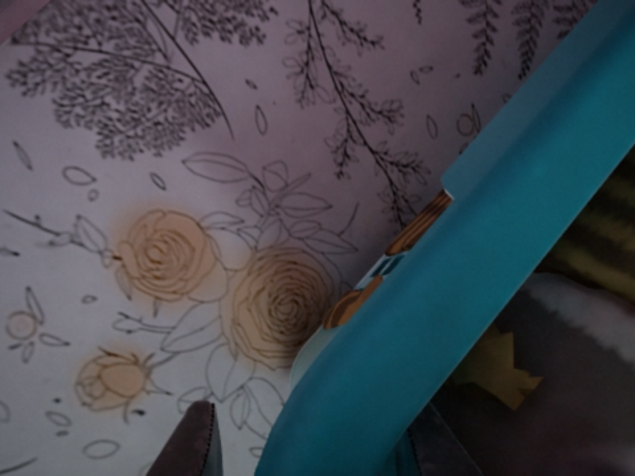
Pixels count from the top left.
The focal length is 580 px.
the camera and pixel (x=195, y=360) more than 9 centimeters apart? True or false?

true

If I'm looking through this camera, how far away is pixel (x=552, y=126)?

Roughly 9.2 centimeters from the viewpoint.

Which of pixel (x=502, y=396) or pixel (x=142, y=336) is the shorter distance from the camera?

Pixel (x=502, y=396) is closer to the camera.

From the camera's point of view, is pixel (x=308, y=311) or pixel (x=417, y=368) farther away?

Pixel (x=308, y=311) is the more distant one.

